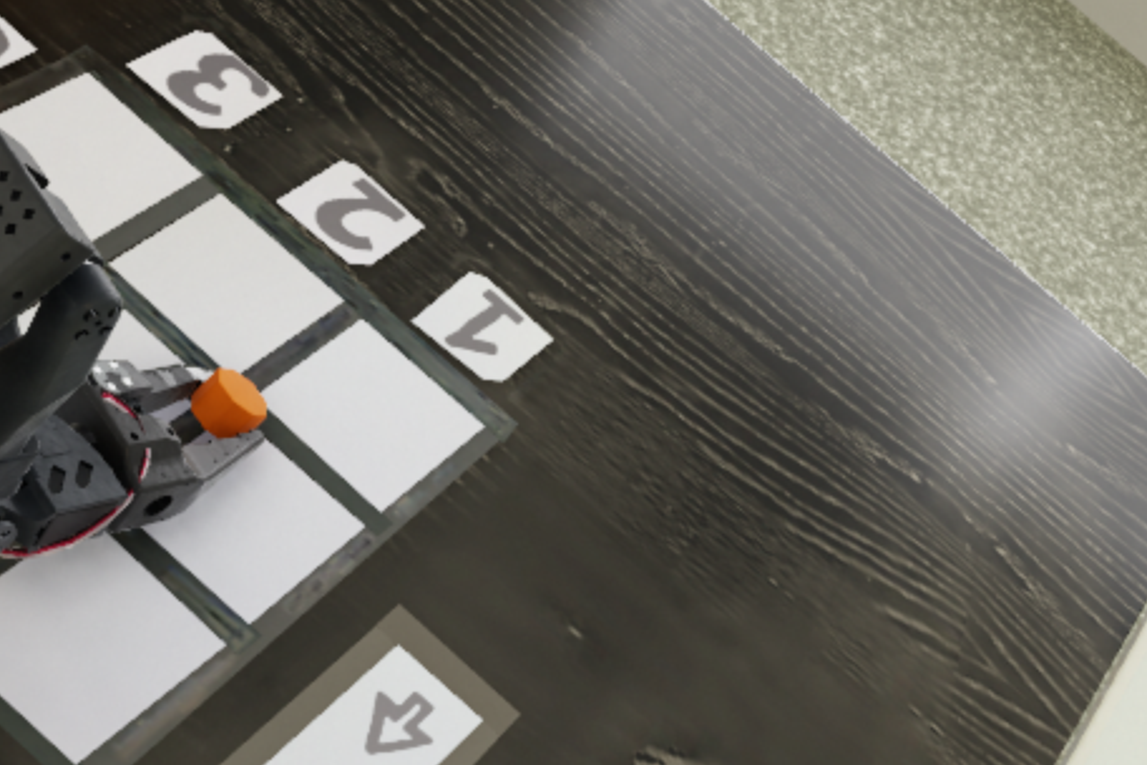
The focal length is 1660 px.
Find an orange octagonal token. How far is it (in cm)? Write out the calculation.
Location: (237, 401)
Edges: (205, 382), (252, 430)
Size in pixels = √((252 − 205)² + (430 − 382)²) = 67 px
Physical size ≈ 3.1 cm
Depth = focal length × physical size / size in pixels = 1660 × 3.1 / 67 = 76.8 cm
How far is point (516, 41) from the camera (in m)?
1.046
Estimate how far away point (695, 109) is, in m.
1.083
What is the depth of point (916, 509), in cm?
97.5
